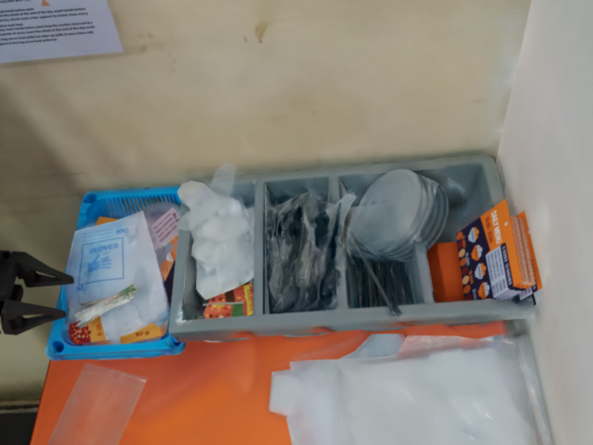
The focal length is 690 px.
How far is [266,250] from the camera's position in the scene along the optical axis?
3.412 ft

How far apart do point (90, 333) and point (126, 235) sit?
0.538 ft

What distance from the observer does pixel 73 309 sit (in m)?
1.027

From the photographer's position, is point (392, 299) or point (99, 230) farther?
point (99, 230)

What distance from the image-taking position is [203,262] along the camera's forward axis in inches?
41.50

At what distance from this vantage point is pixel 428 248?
1022 millimetres

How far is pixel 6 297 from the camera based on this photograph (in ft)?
3.038

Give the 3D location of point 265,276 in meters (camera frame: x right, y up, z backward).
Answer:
(-0.046, -0.079, -1.006)

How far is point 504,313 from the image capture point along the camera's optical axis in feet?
3.057

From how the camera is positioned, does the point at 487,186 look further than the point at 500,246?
Yes

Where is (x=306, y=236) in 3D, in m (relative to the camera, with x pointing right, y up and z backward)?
(0.014, -0.021, -1.021)

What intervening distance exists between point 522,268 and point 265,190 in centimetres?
41.5

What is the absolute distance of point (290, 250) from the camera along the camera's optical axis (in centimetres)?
102.7

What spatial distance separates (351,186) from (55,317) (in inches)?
19.46

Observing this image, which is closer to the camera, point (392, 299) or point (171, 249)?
point (392, 299)

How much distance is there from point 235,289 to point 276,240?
105 mm

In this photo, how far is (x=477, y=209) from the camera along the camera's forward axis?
3.639 ft

